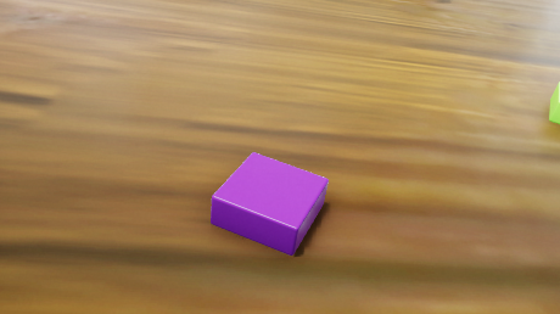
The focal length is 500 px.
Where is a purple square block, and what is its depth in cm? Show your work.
Location: (242, 206)
Edge pixels: (224, 183), (313, 219)
Apparent span = √((313 - 224)² + (219 - 183)²) = 96 px
Real span ≈ 2.9 cm
Depth = focal length · real span / apparent span = 500 · 2.9 / 96 = 15.1 cm
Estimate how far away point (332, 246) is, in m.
0.150
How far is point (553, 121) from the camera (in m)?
0.242
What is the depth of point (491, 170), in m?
0.198
